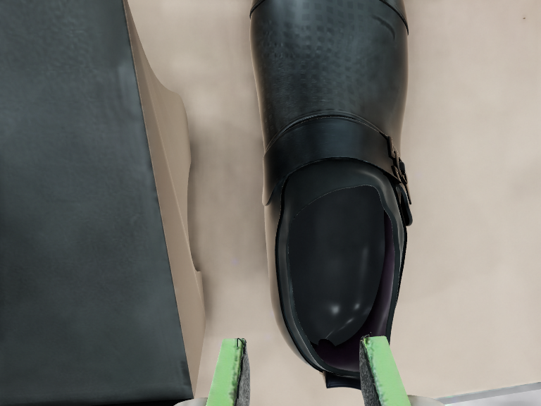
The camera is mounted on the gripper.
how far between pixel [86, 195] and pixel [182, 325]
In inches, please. 3.5
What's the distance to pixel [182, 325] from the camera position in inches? 9.3
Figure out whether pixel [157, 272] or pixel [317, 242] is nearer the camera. pixel [157, 272]
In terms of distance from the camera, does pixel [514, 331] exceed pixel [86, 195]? yes
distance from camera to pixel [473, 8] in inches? 10.5
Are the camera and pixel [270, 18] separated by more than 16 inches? no
